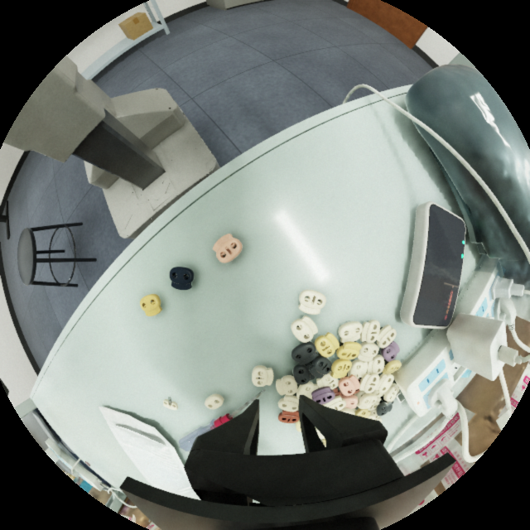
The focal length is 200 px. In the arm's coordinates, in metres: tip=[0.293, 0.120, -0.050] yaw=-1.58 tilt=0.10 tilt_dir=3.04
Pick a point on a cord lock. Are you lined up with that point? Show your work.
Cord lock: pixel (225, 248)
Going straight down, the gripper lands at: (277, 386)
Gap right in the picture ≈ -0.038 m
Gap up in the picture ≈ 0.111 m
Picture right, in the arm's axes = (cos(yaw), sin(yaw)) = (cos(-1.58), sin(-1.58)) = (-0.009, -1.000)
Picture up, in the arm's axes = (-sin(yaw), cos(yaw)) = (1.000, -0.009)
Move = gap right × picture right + gap up × picture up = -0.038 × (-0.009, -1.000) + 0.111 × (1.000, -0.009) = (0.111, 0.037) m
Goal = tip + move = (0.293, 0.120) + (0.111, 0.037) = (0.404, 0.157) m
Length of the move = √(0.111² + 0.037²) = 0.117 m
Lined up (within 0.02 m)? 0.117 ≥ 0.02, so no
